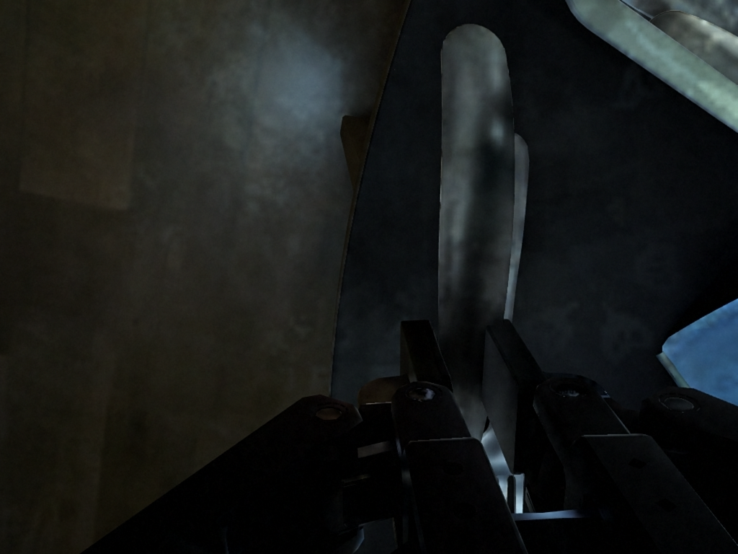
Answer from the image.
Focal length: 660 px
Work out how far the spot at pixel (390, 104) is from the camera's viewpoint. Answer in cm. Digits only. 21.0
Work out how far the spot at pixel (647, 122) is from the camera's viewpoint. Answer in cm. Digits only. 21.9
Work out how far the spot at pixel (651, 374) is from the camera's viewpoint. Answer in cm. Digits only. 25.3
Work out how far the spot at pixel (494, 552) is from the camera's viewpoint. Answer in cm. Digits only. 7.7
Work out how far the spot at pixel (109, 275) is from the camera's viewpoint. Answer in cm. Digits only. 98.1
